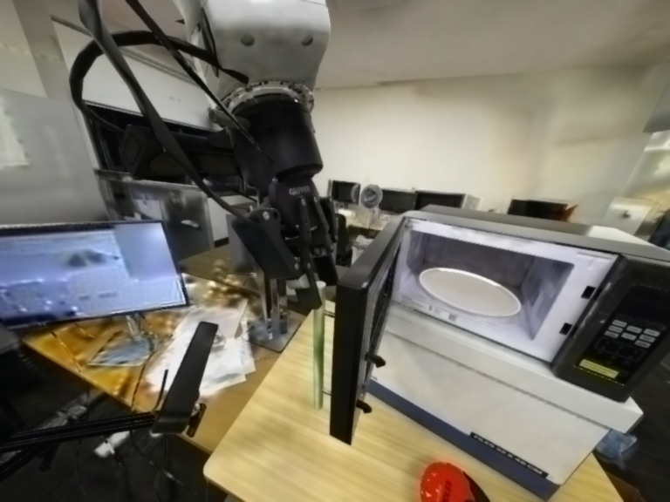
the turntable plate @ column 473, row 299 to the black microwave @ column 569, row 275 depth separation: 182mm
the spot at column 239, row 308 depth from viewpoint: 1079mm
true distance the spot at column 289, row 366 to the black microwave @ column 569, row 275: 770mm
range to the spot at column 289, row 366: 729mm
estimated depth of the spot at column 107, row 243: 707mm
nearer item, the spot at column 618, row 356 vs the spot at column 328, row 460: The spot at column 618, row 356
